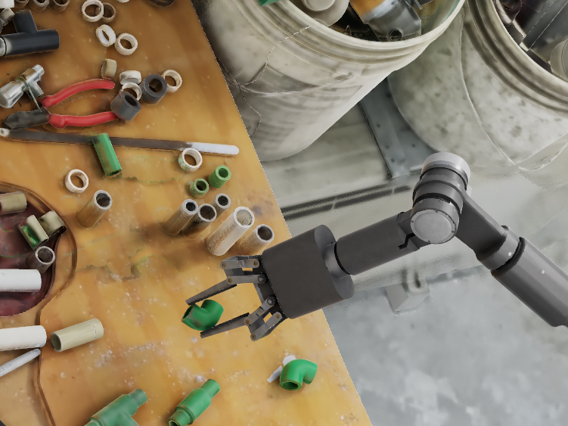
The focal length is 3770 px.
[request] Compare the depth of the red handled pliers near (65, 120) and the spot at pixel (383, 425); which is closer to the camera?
[reply] the red handled pliers near (65, 120)
[request] The spot at pixel (190, 76) and the spot at pixel (424, 309): which is further from the camera?
[reply] the spot at pixel (424, 309)
[request] How far off is the green elbow near (196, 315) from whoever took this picture?
[reply] roughly 448cm
[request] what's the gap in depth from the spot at pixel (13, 163) to the spot at pixel (370, 296)
[reply] roughly 105cm
[request] Can you tell how far the spot at pixel (59, 26) is from the camera?
[reply] roughly 467cm
[request] please estimate depth for the spot at pixel (445, 64)
[reply] roughly 496cm
